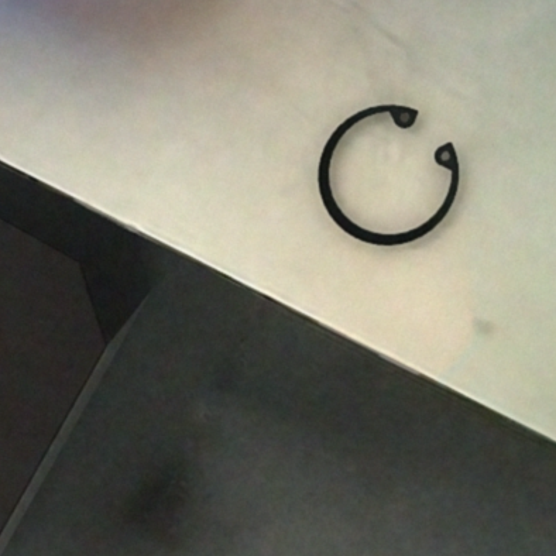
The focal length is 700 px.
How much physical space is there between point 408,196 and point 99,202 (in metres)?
0.081

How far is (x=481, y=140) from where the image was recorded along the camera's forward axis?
0.176 meters

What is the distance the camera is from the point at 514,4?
6.60 inches

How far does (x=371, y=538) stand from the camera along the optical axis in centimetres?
103.1

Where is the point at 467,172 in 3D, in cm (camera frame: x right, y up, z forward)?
(4.9, 2.8, 17.8)

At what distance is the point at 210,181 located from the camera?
181 millimetres

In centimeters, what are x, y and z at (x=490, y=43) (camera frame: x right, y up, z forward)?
(5.4, 5.9, 17.0)

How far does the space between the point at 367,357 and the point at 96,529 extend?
18.20 inches

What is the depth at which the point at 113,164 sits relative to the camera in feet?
0.592

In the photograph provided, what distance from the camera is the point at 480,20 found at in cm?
16.9

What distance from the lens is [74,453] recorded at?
101.1 cm

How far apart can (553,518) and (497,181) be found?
0.975m

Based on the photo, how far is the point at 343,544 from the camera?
40.71 inches

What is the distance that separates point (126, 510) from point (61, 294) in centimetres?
46.2

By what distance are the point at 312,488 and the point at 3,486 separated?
436mm

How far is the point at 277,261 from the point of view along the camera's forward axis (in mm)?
186

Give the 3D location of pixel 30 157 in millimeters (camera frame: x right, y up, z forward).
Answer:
(-64, 31, 181)
